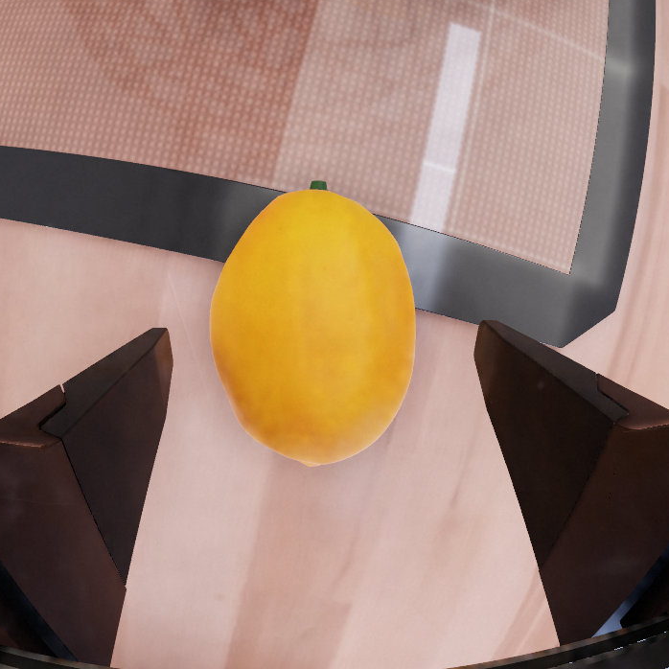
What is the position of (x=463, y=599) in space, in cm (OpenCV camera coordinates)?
(5.4, 10.7, 17.2)

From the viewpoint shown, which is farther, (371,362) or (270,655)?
(270,655)

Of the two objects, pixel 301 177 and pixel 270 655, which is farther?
pixel 270 655

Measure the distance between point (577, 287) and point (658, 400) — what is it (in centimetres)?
6.5

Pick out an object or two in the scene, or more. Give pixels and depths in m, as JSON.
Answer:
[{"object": "orange yellow fruit", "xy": [294, 304], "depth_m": 0.095}]

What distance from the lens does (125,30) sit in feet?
0.410

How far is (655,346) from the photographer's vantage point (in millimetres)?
161

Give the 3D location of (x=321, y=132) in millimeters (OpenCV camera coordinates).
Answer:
(-3, -60, 137)

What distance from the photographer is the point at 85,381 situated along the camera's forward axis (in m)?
0.074

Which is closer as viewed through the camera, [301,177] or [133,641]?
[301,177]

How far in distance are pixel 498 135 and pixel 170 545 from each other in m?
0.181

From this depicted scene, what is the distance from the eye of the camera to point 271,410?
0.337ft

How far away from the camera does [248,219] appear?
139mm

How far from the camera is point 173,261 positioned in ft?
0.465

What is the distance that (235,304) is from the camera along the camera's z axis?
10.2 centimetres

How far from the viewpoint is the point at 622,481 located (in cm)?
6.1

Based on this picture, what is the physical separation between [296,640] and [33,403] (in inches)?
6.23

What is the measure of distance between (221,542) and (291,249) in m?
0.116
